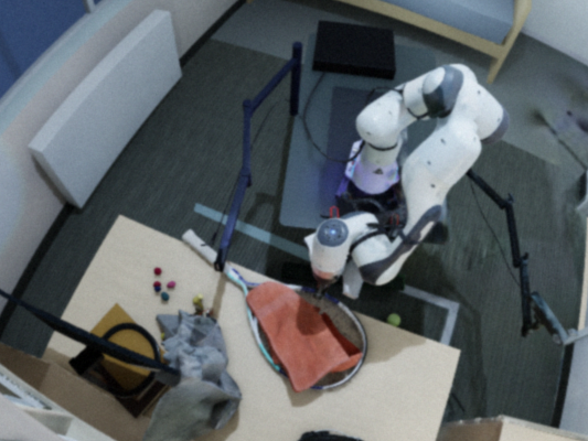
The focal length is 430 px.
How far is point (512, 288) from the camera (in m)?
2.25
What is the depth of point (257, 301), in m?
1.22
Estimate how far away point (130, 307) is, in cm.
120.1
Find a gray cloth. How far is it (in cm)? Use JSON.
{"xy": [173, 418], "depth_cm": 79.3}
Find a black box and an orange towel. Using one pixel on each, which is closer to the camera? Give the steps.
Black box: pixel (375, 43), depth: about 173.2 cm
Orange towel: pixel (308, 352), depth: about 114.6 cm
Comparison: 114.6 < 173.2
Answer: orange towel
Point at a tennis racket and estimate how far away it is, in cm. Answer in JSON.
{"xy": [325, 387], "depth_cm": 116.6}
